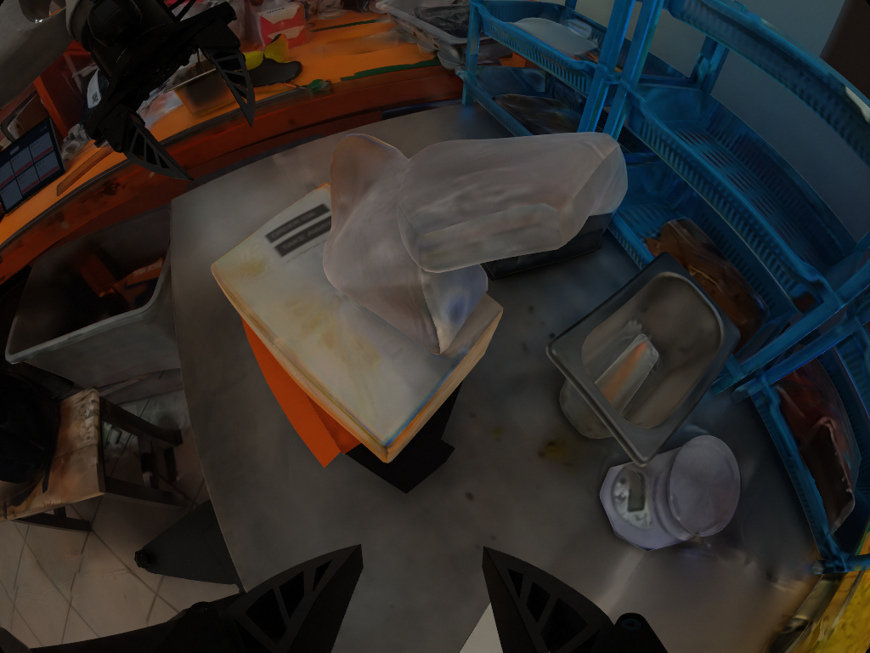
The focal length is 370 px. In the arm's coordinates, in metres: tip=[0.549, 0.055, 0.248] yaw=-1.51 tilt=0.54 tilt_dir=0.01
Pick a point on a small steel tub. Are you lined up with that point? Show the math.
Small steel tub: pixel (641, 388)
Where the gripper would land: (421, 540)
Offset right in the picture ≈ 0.218 m
Offset up in the picture ≈ 0.129 m
Picture right, in the arm's axes = (cos(yaw), sin(yaw)) = (cos(-1.51), sin(-1.51)) = (0.061, -0.998)
Picture up, in the arm's axes = (-sin(yaw), cos(yaw)) = (0.998, 0.061)
Move = offset right × picture right + offset up × picture up = 0.218 × (0.061, -0.998) + 0.129 × (0.998, 0.061) = (0.142, -0.210) m
Target = tip + move = (0.549, 0.055) + (0.142, -0.210) = (0.691, -0.155) m
Distance to move = √(0.142² + (-0.210)²) = 0.254 m
Lined up (within 0.02 m)? 0.254 ≥ 0.02, so no
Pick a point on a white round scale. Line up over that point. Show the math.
White round scale: pixel (710, 477)
Where the gripper would land: (421, 540)
Offset right in the picture ≈ 0.265 m
Offset up in the picture ≈ 0.027 m
Picture right, in the arm's axes = (cos(yaw), sin(yaw)) = (cos(-1.51), sin(-1.51)) = (0.061, -0.998)
Picture up, in the arm's axes = (-sin(yaw), cos(yaw)) = (0.998, 0.061)
Move = offset right × picture right + offset up × picture up = 0.265 × (0.061, -0.998) + 0.027 × (0.998, 0.061) = (0.043, -0.263) m
Target = tip + move = (0.549, 0.055) + (0.043, -0.263) = (0.592, -0.208) m
Distance to move = √(0.043² + (-0.263)²) = 0.266 m
Lined up to begin with (within 0.02 m)? 0.266 ≥ 0.02, so no
